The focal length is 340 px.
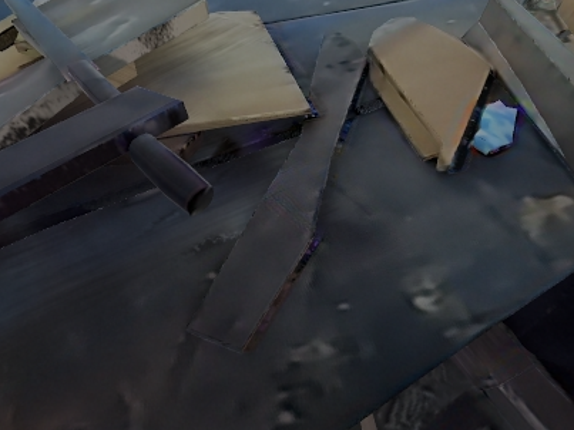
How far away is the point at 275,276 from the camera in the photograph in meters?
0.247

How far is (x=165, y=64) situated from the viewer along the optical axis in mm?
338

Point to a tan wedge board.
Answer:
(426, 53)

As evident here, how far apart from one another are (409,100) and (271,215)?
22.3 cm

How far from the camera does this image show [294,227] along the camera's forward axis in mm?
272

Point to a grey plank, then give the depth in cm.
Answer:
[559, 84], 36.2 cm

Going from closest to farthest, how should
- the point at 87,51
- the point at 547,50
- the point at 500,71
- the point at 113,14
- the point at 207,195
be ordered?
the point at 207,195 < the point at 87,51 < the point at 113,14 < the point at 547,50 < the point at 500,71

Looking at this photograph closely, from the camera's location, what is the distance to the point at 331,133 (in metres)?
0.336

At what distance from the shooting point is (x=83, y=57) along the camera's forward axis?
0.244 meters

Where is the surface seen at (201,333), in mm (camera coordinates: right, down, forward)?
(-56, 77, 221)

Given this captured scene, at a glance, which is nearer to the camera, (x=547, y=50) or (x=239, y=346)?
(x=239, y=346)

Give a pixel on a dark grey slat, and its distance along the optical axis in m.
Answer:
[232,298], 0.235 m

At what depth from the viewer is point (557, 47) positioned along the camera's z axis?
1.257 feet

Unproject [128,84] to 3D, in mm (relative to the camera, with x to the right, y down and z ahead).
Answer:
(-150, -123, 309)

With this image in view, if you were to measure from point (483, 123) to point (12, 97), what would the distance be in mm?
446

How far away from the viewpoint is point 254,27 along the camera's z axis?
1.355ft

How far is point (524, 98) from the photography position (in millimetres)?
404

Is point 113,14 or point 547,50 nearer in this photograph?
point 113,14

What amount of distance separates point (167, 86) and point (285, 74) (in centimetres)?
12.4

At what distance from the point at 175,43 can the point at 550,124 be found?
419 mm
